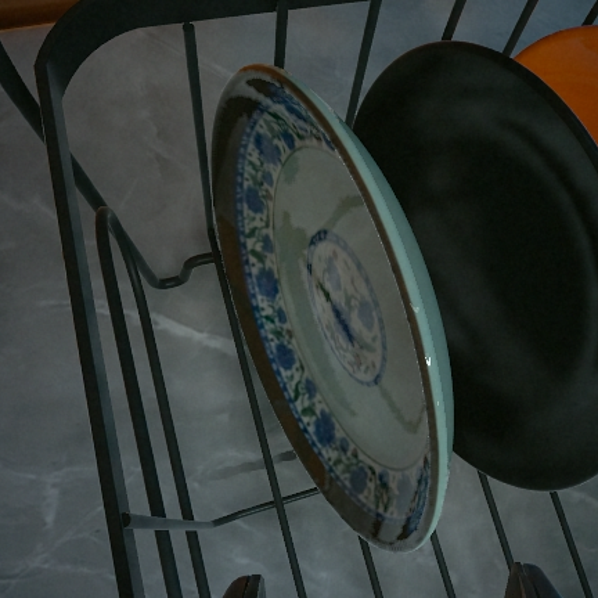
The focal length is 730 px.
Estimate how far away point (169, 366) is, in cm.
29.6
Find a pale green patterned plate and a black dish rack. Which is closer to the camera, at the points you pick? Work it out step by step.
Pale green patterned plate: pixel (374, 460), depth ≈ 24.5 cm
Black dish rack: pixel (51, 68), depth ≈ 16.2 cm
Compare the depths: 16.2 < 24.5
Closer to the camera: black dish rack
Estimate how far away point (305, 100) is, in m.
0.174
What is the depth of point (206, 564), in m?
0.275
